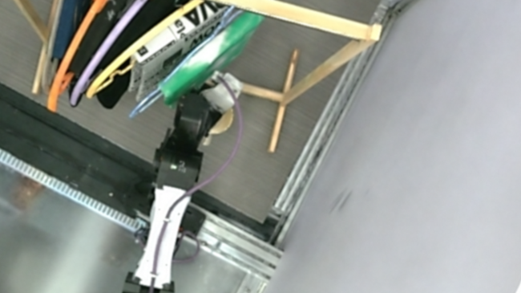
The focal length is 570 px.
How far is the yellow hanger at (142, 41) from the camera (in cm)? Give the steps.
Actual size ≈ 23.8 cm
Edges: (86, 94), (183, 5)
Size in pixels = √((183 − 86)² + (94 − 5)²) = 132 px
Distance from the camera = focal length × actual size / size in pixels = 570 × 23.8 / 132 = 102.8 cm
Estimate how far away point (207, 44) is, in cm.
106.2
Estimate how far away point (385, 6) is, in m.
1.51
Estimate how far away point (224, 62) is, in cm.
119.4
